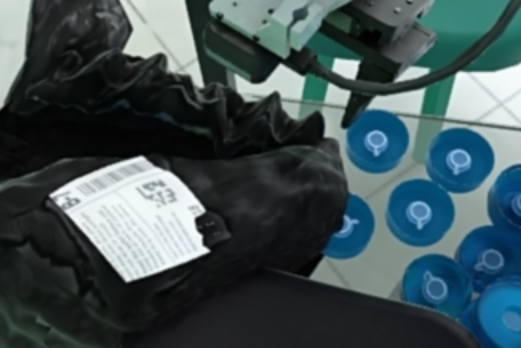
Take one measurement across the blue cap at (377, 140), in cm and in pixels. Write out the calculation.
Actual size ≈ 6.1 cm
Edges: (377, 109), (377, 173)
Apparent size = 173 - 109 = 64 px
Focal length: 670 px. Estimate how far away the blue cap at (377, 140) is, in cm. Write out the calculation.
Depth = focal length · actual size / apparent size = 670 · 6.1 / 64 = 63.9 cm
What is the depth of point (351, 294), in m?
0.51
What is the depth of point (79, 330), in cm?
49.2
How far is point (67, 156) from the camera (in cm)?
66.0
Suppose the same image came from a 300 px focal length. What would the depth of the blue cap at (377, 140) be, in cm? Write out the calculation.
Depth = focal length · actual size / apparent size = 300 · 6.1 / 64 = 28.6 cm
